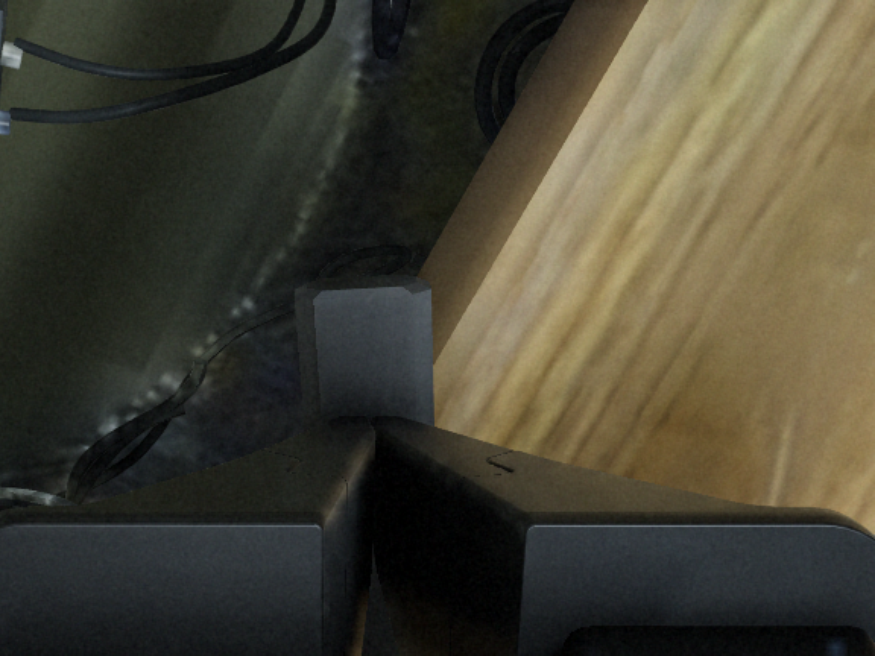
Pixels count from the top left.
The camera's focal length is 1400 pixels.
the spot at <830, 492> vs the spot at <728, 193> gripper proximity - the spot at <728, 193>
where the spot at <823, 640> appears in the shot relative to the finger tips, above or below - below
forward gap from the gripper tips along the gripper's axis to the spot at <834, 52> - 3.8 cm
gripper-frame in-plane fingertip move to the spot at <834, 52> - right by 6.7 cm, up by 4.3 cm
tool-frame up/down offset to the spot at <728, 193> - up by 2.2 cm
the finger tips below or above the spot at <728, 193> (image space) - below
